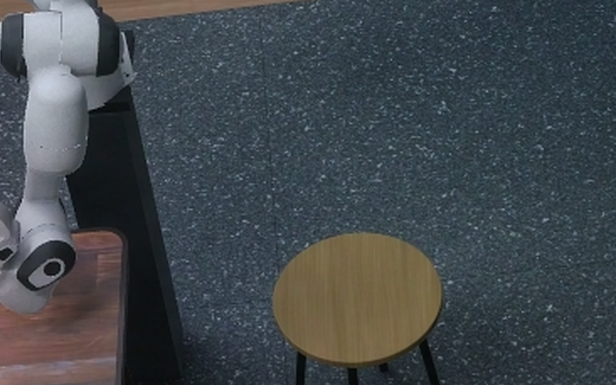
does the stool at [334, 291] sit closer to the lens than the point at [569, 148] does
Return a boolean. true
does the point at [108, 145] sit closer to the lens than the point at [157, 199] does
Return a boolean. true
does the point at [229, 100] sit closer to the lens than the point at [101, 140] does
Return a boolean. false
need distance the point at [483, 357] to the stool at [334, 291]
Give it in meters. 0.56
